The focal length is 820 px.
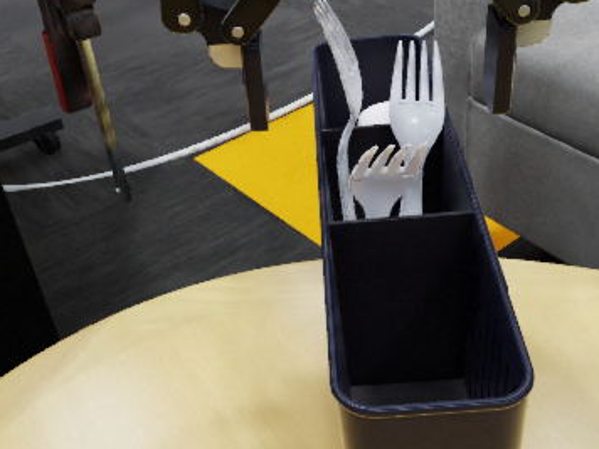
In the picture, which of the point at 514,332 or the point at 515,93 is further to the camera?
the point at 515,93

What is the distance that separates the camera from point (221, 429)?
0.380m

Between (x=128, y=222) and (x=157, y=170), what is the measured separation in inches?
6.80

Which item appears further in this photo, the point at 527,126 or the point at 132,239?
the point at 132,239

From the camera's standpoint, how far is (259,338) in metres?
0.426

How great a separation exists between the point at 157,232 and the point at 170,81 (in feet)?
1.975

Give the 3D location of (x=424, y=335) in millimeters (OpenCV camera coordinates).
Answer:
(53, 47, 349)

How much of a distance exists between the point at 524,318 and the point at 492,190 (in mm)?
705

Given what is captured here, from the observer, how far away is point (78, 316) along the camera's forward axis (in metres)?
1.284

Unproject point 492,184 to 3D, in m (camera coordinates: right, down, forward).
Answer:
(0.258, -0.054, 1.100)

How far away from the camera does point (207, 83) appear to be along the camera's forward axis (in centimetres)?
190.7

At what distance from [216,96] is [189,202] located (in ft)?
1.365

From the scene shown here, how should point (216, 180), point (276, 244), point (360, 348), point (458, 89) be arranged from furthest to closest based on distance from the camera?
point (216, 180)
point (276, 244)
point (458, 89)
point (360, 348)

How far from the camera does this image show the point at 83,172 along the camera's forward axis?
5.364 feet

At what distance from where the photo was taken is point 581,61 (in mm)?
920

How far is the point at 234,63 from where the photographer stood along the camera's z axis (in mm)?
302

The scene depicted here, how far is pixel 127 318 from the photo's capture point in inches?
17.58

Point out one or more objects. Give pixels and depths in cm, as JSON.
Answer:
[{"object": "white fork", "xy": [387, 184], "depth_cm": 30.4}]
